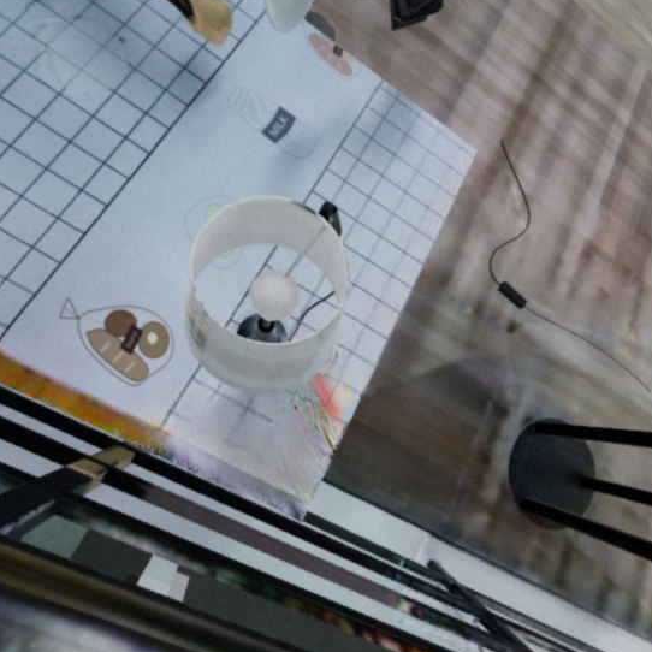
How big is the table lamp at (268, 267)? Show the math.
Real size ≈ 23.2 cm
Opposite edges: (256, 393), (275, 196)
Apparent size = √((275 − 256)² + (393 − 196)²) = 198 px
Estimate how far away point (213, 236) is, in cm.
33.9
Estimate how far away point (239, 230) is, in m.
0.38
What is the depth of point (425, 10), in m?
0.68
